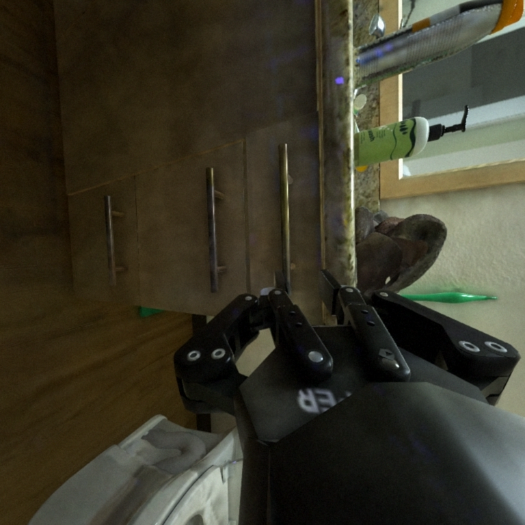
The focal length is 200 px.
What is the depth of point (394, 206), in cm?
68.3
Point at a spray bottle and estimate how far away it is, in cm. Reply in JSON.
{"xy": [473, 15], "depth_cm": 25.1}
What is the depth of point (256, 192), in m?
0.311
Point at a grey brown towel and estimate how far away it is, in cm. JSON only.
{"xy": [375, 241], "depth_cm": 32.7}
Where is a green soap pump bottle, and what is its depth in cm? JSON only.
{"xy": [389, 135], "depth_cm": 37.5}
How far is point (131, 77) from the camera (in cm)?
42.3
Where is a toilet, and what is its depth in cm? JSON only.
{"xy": [196, 499], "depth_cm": 54.8}
